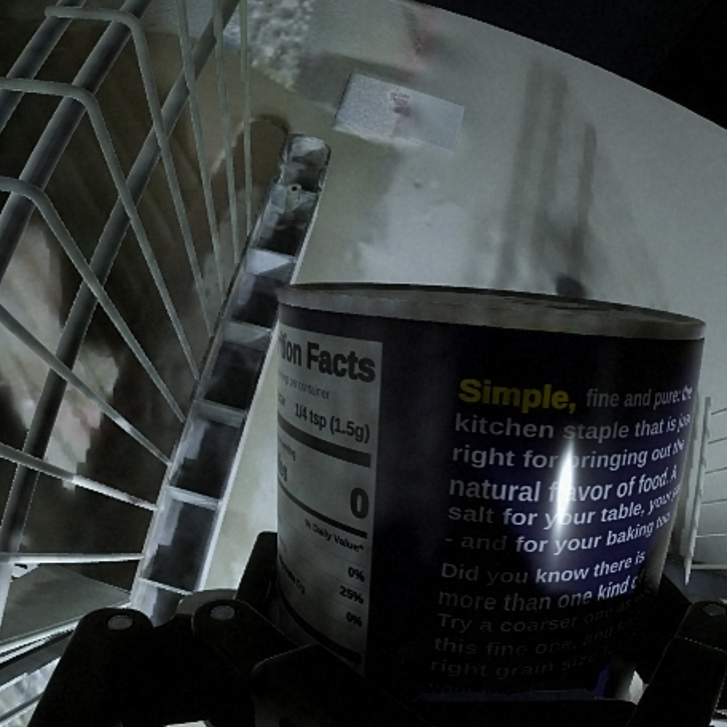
- Does pixel [247, 625] appear deeper in the image than the long narrow strip seen at [176, 518]? Write 1 for yes and 0 for no.
- 0
- Using depth, how far is pixel [247, 625] from the long narrow strip seen at [176, 518] (cm)?
- 25.6 centimeters
- Estimate the distance that separates pixel [453, 501] and pixel [271, 490]. Report lengths in cm.
- 34.4 centimeters
- how far away is pixel [113, 464] from pixel [228, 385]
Report lengths in cm.
- 11.2 centimeters
- camera to pixel [26, 416] distance pls
Report lengths in cm.
- 40.9 centimeters
- Straight-line distance, pixel [26, 416] to pixel [287, 195] (cm)?
- 24.0 centimeters
- Which is farther from the spot the photo was taken from, pixel [287, 195] or pixel [453, 501]?
- Pixel [287, 195]
- What depth does the camera see pixel [271, 490] at (cm)?
- 41.9 centimeters
